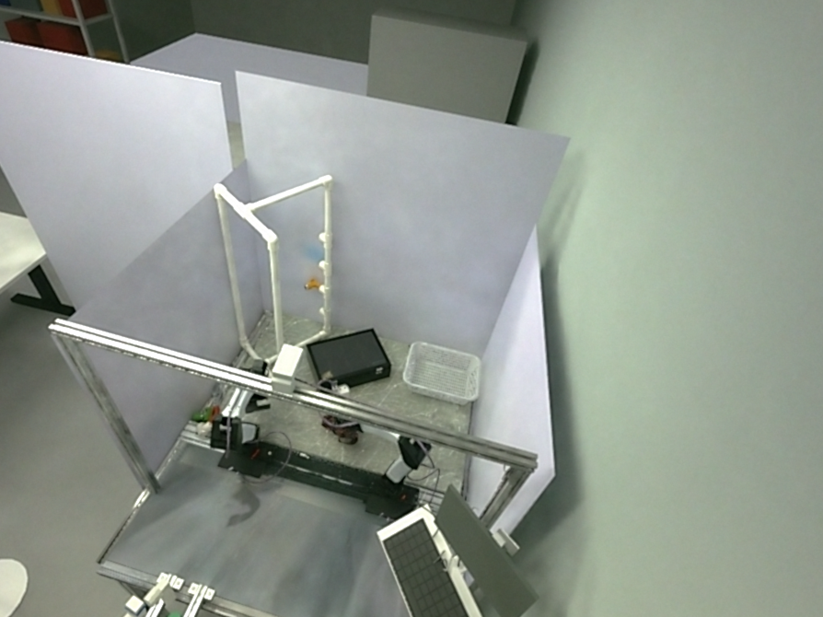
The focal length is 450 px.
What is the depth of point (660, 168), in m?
0.99
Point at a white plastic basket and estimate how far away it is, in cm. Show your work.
Pixel: (414, 355)
Edges: (406, 364), (479, 382)
Apparent span = sqrt((479 - 406)^2 + (382 - 364)^2) = 75 px
True span ≈ 35.2 cm
Depth = focal length * true span / apparent span = 450 * 35.2 / 75 = 211.2 cm
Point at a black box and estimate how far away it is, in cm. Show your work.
Pixel: (364, 348)
Edges: (311, 370), (385, 352)
Apparent span = sqrt((385 - 311)^2 + (370 - 352)^2) = 76 px
True span ≈ 36.3 cm
Depth = focal length * true span / apparent span = 450 * 36.3 / 76 = 214.9 cm
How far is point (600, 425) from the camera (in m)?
1.01
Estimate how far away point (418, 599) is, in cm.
125.2
